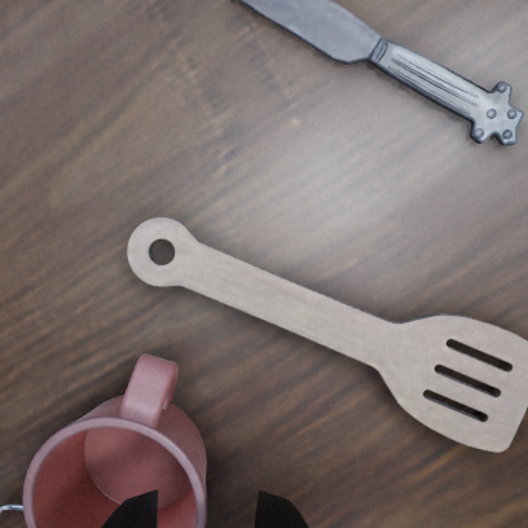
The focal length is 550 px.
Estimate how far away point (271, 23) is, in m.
0.191
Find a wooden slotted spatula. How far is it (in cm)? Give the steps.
Location: (253, 287)
Edge pixels: (137, 226), (527, 407)
Apparent span = √((527 − 137)² + (407 − 226)²) = 430 px
Actual span ≈ 15.2 cm
Distance = focal length × actual span / apparent span = 550 × 15.2 / 430 = 19.4 cm
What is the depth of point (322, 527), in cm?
21.4
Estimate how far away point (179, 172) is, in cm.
20.0
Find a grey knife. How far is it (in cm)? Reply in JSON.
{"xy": [325, 38], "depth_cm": 18.7}
